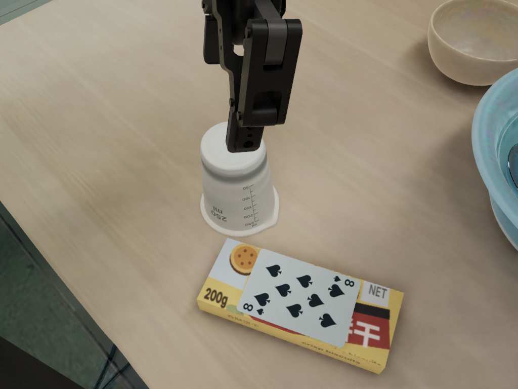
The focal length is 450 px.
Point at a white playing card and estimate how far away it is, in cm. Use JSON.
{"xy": [318, 316], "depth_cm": 34.2}
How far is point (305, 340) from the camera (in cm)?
33.9
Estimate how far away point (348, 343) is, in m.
0.332
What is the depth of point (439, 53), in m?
0.488
